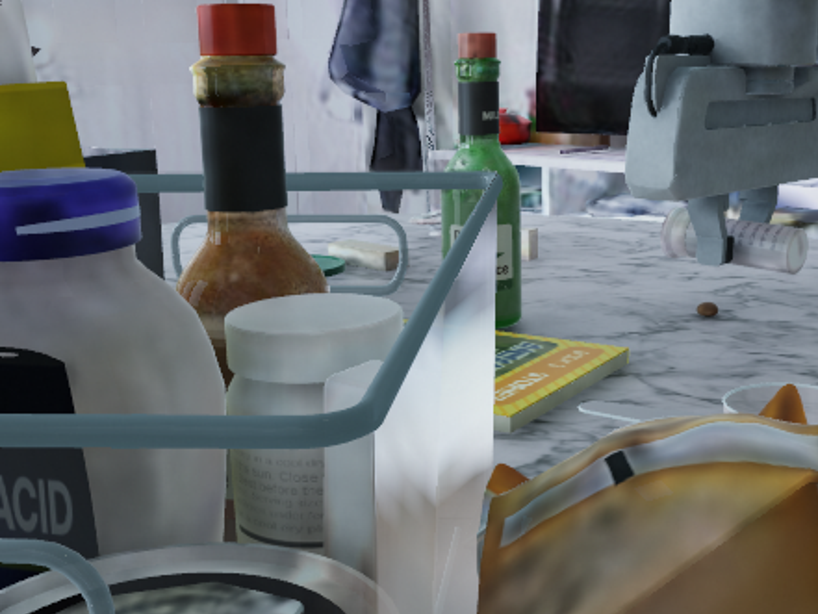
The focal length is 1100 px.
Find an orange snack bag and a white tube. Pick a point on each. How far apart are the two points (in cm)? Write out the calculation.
Orange snack bag: pixel (672, 529), depth ≈ 24.1 cm
White tube: pixel (766, 238), depth ≈ 66.9 cm
Difference across the image ≈ 16.3 cm
Depth difference = 66.9 − 24.1 = 42.8 cm
Distance = √(difference across the image² + depth difference²) = √(16.3² + 42.8²) = 45.8 cm
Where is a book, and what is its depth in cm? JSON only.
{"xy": [559, 371], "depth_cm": 54.9}
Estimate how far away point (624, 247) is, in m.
0.949
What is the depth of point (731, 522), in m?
0.239
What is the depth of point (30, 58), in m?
0.313
